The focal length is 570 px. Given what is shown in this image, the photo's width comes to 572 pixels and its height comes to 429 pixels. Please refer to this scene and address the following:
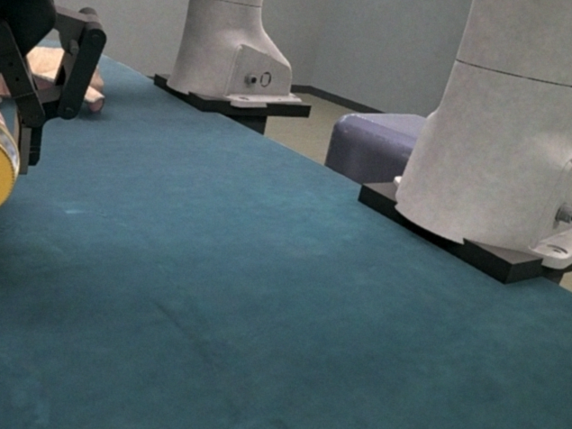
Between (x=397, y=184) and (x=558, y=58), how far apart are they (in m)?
0.193

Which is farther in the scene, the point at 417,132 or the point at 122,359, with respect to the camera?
the point at 417,132

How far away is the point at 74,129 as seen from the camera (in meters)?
0.615

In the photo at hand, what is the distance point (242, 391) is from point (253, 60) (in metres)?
0.665

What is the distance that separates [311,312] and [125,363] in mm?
129

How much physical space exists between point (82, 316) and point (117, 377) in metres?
0.053

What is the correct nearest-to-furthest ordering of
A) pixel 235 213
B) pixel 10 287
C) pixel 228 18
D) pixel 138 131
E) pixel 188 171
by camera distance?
pixel 10 287
pixel 235 213
pixel 188 171
pixel 138 131
pixel 228 18

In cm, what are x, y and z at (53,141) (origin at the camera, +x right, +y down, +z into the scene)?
(-23.5, -7.4, 56.1)

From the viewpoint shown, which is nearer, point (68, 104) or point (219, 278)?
point (68, 104)

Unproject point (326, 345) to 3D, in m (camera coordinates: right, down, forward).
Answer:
(0.023, 0.075, 0.332)

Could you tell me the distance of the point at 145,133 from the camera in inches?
25.84

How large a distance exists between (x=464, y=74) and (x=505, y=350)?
0.235m

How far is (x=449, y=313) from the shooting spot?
1.323 feet

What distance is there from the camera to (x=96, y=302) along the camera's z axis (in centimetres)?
31.9

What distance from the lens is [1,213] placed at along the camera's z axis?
1.290ft

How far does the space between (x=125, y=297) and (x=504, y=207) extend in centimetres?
32.0

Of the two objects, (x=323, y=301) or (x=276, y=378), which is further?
(x=323, y=301)

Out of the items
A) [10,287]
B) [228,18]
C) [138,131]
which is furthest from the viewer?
[228,18]

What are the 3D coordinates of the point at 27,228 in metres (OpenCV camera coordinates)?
(-0.178, 0.010, 0.381)

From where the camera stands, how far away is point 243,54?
0.842 meters

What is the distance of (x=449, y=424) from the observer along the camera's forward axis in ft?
0.959

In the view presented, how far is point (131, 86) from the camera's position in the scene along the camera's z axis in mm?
890

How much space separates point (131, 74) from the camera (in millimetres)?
984
